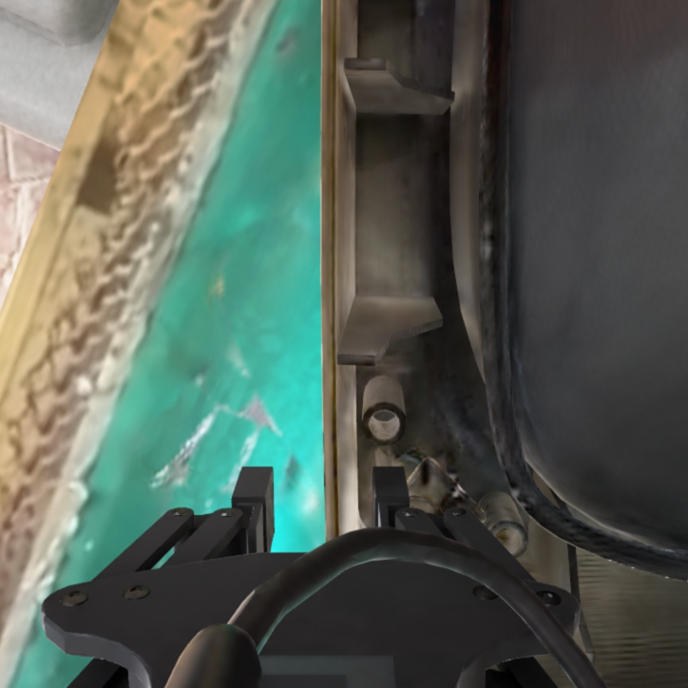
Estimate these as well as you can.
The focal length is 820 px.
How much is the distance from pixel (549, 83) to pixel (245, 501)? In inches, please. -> 4.4 in
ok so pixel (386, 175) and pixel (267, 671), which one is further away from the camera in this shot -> Pixel (386, 175)
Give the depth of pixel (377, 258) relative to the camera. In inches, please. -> 11.1 in
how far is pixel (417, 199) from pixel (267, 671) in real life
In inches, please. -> 7.4 in
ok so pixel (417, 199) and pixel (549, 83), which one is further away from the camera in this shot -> Pixel (417, 199)
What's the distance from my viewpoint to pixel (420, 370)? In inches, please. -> 11.4 in
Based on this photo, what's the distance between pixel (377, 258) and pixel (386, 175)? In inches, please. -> 1.1 in
